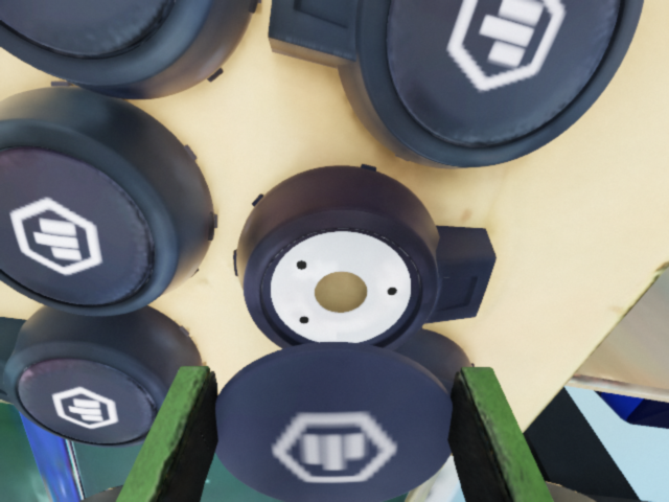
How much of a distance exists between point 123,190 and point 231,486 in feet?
1.522

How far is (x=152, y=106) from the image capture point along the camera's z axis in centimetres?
14.1

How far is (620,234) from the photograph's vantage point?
0.572 ft

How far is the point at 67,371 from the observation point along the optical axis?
0.170m

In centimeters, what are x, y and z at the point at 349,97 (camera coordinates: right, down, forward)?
(0.5, -5.4, 13.2)

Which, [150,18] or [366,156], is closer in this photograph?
[150,18]

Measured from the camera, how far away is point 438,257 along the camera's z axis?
15.3cm

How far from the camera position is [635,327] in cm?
36.0

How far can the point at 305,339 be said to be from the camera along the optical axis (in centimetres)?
16.9

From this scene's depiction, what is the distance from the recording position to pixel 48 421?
0.619 feet

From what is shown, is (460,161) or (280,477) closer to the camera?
(280,477)

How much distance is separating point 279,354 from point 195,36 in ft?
0.303

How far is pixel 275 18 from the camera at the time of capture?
11.2 cm

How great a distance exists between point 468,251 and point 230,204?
10.5 cm

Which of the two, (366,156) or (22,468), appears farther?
(22,468)

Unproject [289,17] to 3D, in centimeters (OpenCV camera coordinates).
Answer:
(-1.4, -7.0, 11.1)

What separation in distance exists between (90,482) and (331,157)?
535mm
